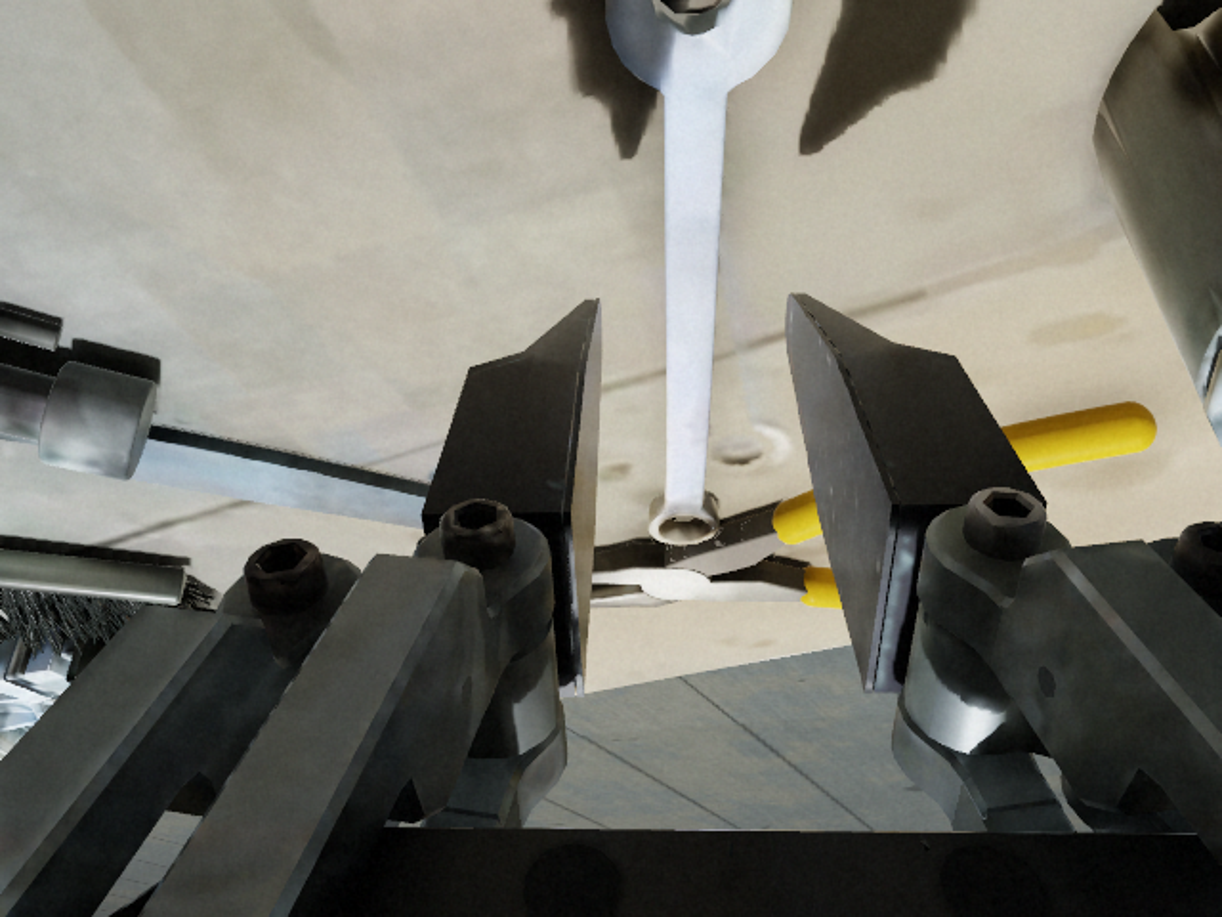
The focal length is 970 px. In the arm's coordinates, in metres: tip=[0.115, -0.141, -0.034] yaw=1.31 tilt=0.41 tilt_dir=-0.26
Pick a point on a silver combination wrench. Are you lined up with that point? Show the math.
Silver combination wrench: at (663, 44)
Spot straight below the gripper: (686, 189)
Error right in the image ≈ -0.003 m
Error up in the image ≈ 0.024 m
Image right, in the arm's axes = (cos(yaw), sin(yaw)) = (cos(1.31), sin(1.31)) = (0.258, 0.966)
Image up, in the arm's axes = (-sin(yaw), cos(yaw)) = (-0.966, 0.258)
Move = error right × image right + error up × image up = -0.003 × (0.258, 0.966) + 0.024 × (-0.966, 0.258) = (-0.024, 0.003) m
Goal = tip + move = (0.115, -0.141) + (-0.024, 0.003) = (0.091, -0.138) m
Distance to move = √((-0.024)² + 0.003²) = 0.024 m
Lined up (within 0.02 m)? 0.024 ≥ 0.02, so no
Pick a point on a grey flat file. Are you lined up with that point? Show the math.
Grey flat file: at (193, 461)
Spot straight below the gripper: (686, 189)
Error right in the image ≈ -0.105 m
Error up in the image ≈ -0.072 m
Image right, in the arm's axes = (cos(yaw), sin(yaw)) = (cos(1.31), sin(1.31)) = (0.258, 0.966)
Image up, in the arm's axes = (-sin(yaw), cos(yaw)) = (-0.966, 0.258)
Move = error right × image right + error up × image up = -0.105 × (0.258, 0.966) + (-0.072) × (-0.966, 0.258) = (0.042, -0.120) m
Goal = tip + move = (0.115, -0.141) + (0.042, -0.120) = (0.157, -0.261) m
Distance to move = √(0.042² + (-0.120)²) = 0.127 m
Lined up (within 0.02 m)? 0.127 ≥ 0.02, so no
